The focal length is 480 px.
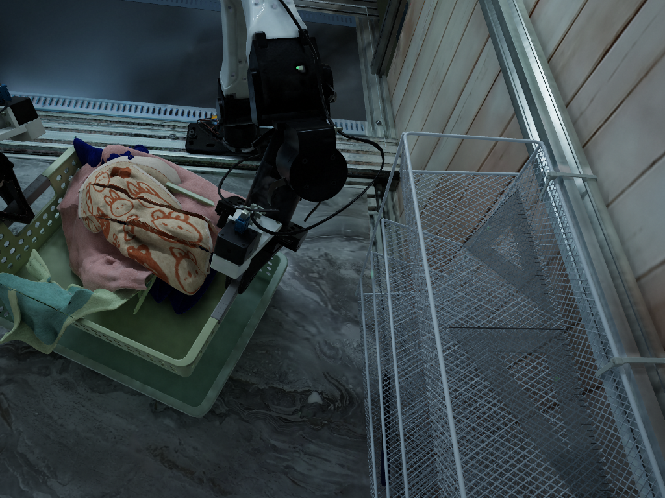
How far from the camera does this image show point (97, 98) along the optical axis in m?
0.925

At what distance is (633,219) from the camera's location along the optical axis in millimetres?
356

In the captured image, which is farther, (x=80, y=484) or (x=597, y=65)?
(x=80, y=484)

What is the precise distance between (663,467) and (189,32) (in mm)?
1132

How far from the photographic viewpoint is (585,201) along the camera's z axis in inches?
14.90

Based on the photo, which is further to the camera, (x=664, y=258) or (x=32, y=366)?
(x=32, y=366)

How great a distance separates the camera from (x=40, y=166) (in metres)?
0.825

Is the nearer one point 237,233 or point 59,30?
point 237,233

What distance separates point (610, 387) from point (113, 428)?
0.585 metres

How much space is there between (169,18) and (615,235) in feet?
3.511

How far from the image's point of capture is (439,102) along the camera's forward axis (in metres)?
0.777

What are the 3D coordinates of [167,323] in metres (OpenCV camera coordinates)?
(-0.214, 0.097, 0.618)

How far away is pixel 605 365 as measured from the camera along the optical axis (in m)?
0.313

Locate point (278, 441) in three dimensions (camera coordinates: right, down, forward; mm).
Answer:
(-74, 264, 651)

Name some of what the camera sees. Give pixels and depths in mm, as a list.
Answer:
- cream towel (152, 239): 552 mm

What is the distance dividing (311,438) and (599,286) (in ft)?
1.505

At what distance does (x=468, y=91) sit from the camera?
2.196 ft

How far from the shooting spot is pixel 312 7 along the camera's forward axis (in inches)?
47.17
